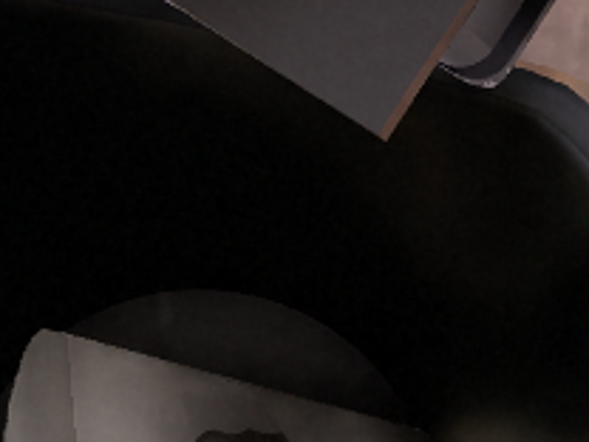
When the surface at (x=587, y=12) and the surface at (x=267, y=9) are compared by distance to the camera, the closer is the surface at (x=267, y=9).
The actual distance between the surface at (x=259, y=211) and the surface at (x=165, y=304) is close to 5 centimetres.
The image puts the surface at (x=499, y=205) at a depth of 94 centimetres.
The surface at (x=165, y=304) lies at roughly 103 centimetres from the camera.
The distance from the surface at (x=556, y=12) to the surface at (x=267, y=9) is 30 centimetres.
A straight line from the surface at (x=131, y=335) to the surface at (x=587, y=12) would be 11 centimetres long.
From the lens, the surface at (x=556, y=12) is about 105 centimetres away.
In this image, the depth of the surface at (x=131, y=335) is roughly 103 centimetres.
